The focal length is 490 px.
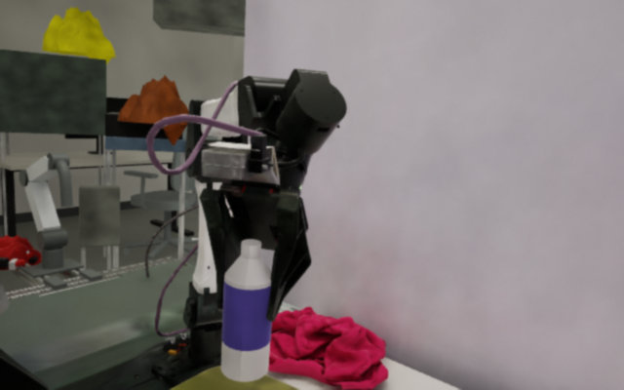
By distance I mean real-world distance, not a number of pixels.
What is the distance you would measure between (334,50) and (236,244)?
62.7cm

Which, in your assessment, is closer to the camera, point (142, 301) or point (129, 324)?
point (129, 324)

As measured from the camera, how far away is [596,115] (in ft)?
2.393

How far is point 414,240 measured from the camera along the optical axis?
950mm

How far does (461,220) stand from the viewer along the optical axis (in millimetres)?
884

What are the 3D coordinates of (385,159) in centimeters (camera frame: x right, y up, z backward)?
(14.7, 7.1, -97.4)

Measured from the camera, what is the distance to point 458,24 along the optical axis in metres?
0.850

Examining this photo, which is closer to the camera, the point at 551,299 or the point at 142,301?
the point at 551,299

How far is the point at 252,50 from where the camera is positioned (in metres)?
1.185

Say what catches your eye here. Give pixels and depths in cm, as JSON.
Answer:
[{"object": "white bottle", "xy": [251, 332], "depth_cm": 47.8}]

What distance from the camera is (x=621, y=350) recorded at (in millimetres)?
740

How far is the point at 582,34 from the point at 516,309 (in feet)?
1.485

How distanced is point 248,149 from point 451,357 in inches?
27.01

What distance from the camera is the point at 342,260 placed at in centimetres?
107.2

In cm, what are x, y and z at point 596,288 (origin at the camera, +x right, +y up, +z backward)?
(43.9, -14.4, -75.4)

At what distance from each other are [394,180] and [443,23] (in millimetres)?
302

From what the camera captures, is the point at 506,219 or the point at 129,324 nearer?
the point at 506,219

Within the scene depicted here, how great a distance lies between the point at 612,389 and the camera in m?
0.753
